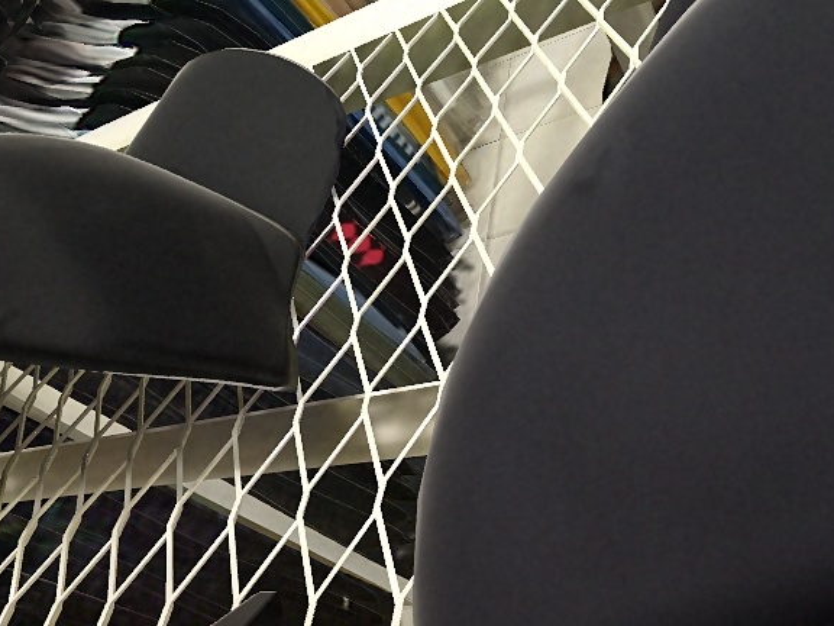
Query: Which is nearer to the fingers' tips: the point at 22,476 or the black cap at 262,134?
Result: the black cap at 262,134
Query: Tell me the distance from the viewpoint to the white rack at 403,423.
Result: 264 millimetres
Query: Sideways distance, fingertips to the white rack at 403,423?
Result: left: 38 millimetres
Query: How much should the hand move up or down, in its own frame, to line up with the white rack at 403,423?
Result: down: 54 millimetres
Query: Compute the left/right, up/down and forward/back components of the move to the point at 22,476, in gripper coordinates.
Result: left: 246 millimetres, down: 131 millimetres, forward: 223 millimetres
